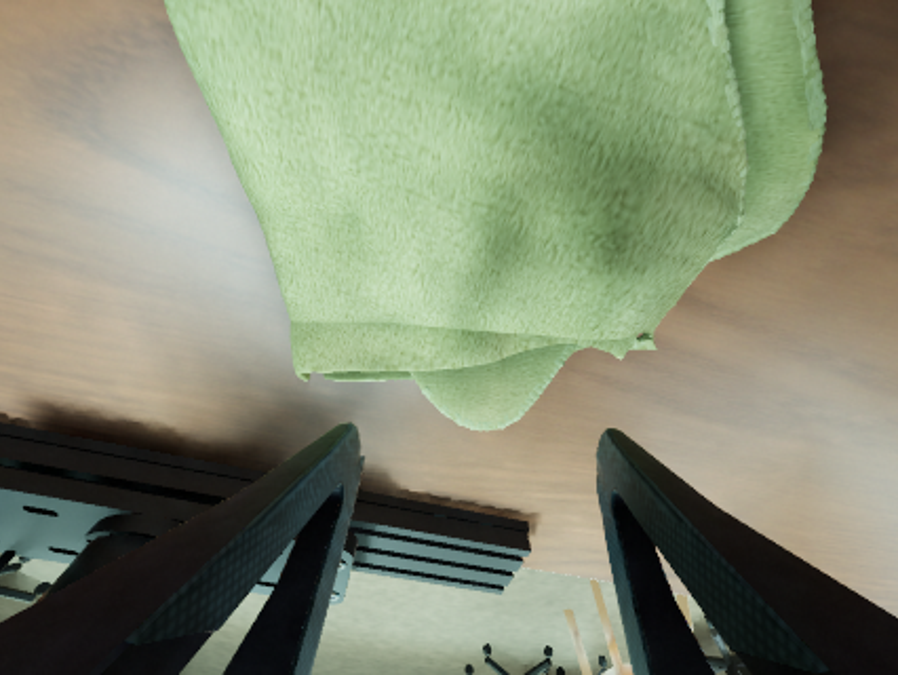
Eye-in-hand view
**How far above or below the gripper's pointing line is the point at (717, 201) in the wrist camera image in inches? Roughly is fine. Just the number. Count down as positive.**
-2

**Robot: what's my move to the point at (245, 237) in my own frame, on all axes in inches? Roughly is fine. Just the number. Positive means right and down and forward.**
(-4, -1, +3)

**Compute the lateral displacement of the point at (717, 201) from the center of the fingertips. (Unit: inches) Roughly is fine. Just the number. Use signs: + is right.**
+2

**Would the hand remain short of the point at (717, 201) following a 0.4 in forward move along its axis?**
Yes.

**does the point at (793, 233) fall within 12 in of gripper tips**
Yes.

